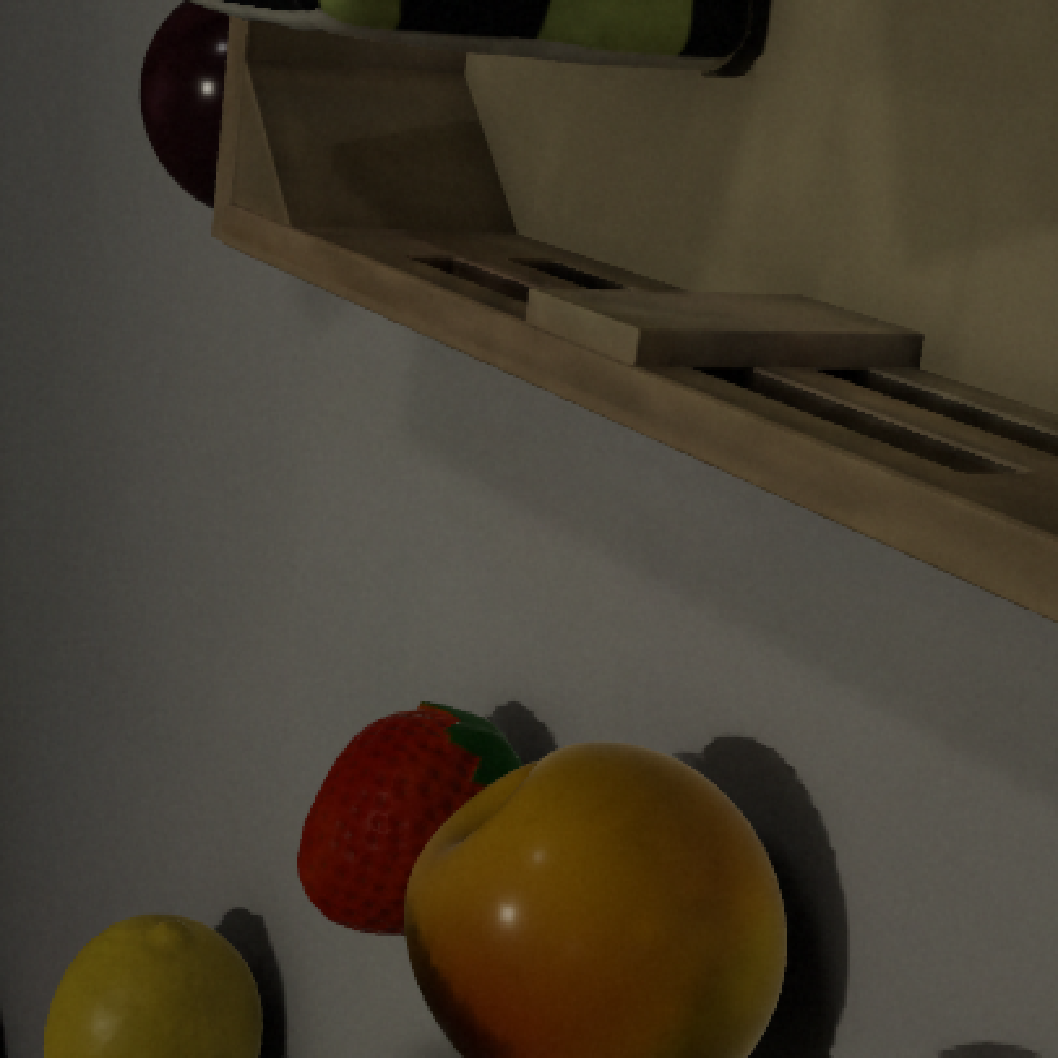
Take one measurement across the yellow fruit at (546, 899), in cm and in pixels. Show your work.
True size ~ 5.9 cm
Edge pixels: (404, 899), (781, 899)
Size in pixels = 781 - 404 = 377 px
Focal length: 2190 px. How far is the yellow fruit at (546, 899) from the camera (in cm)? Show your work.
Distance from the camera = focal length * true size / size in pixels = 2190 * 5.9 / 377 = 34.3 cm
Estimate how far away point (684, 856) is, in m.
0.329
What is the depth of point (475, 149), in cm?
43.5
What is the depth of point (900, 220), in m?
0.323
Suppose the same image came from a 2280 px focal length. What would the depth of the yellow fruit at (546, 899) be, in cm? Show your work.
Distance from the camera = focal length * true size / size in pixels = 2280 * 5.9 / 377 = 35.7 cm
